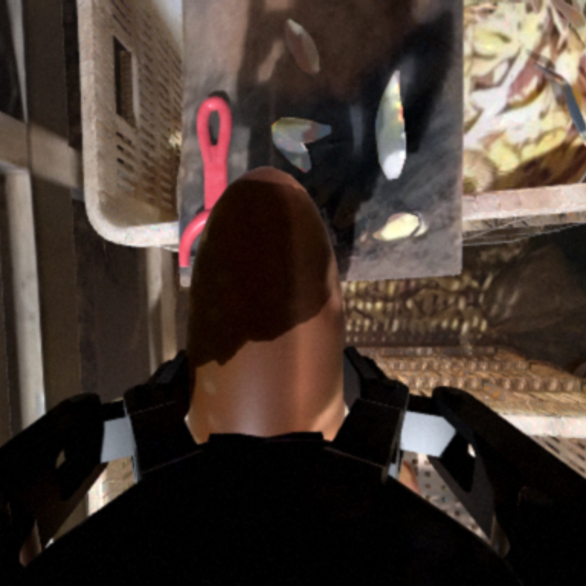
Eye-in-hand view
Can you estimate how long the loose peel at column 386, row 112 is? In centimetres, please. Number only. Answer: 6.5
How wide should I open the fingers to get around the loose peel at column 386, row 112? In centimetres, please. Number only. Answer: 2.1
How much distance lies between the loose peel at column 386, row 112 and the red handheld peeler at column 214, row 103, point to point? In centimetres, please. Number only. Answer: 13.3
